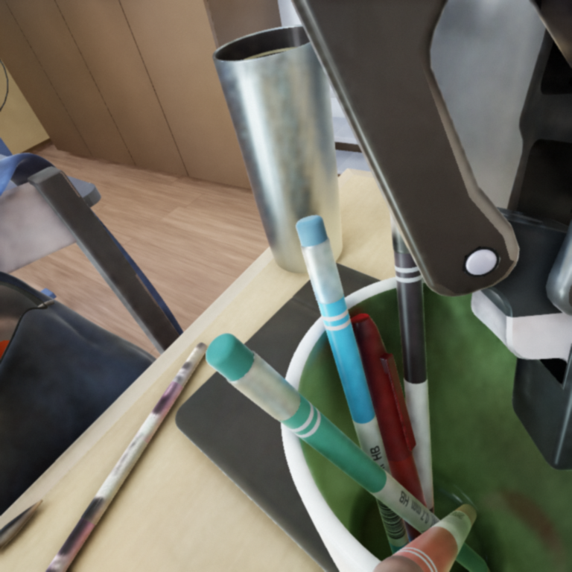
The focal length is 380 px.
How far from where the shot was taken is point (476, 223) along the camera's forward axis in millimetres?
57

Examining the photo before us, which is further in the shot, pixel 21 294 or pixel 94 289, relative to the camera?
pixel 94 289

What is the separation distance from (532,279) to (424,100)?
0.04 metres

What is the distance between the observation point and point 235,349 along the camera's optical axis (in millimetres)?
71

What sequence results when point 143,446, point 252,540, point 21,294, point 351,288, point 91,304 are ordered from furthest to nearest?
point 91,304, point 21,294, point 351,288, point 143,446, point 252,540

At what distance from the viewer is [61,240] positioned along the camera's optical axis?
1.526 feet

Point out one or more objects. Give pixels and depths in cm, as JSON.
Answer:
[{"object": "teal pencil", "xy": [222, 348], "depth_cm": 7.0}, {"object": "chair", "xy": [52, 212], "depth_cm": 44.9}, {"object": "mottled pen", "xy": [124, 469], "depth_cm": 25.7}]

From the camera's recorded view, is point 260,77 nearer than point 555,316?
No

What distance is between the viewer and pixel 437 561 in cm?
6.2

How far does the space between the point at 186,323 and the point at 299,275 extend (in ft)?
3.78

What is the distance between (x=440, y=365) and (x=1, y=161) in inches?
19.51

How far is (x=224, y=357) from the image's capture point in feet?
0.23

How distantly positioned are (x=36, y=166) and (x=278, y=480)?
1.518 feet

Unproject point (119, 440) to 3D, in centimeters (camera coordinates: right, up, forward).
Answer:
(-12.2, -11.3, 28.2)

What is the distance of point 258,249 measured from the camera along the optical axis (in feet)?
5.56

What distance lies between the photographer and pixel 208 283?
1.59 metres

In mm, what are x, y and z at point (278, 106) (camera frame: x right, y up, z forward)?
(-5, 121, 259)

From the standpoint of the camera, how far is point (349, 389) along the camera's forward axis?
0.11 m
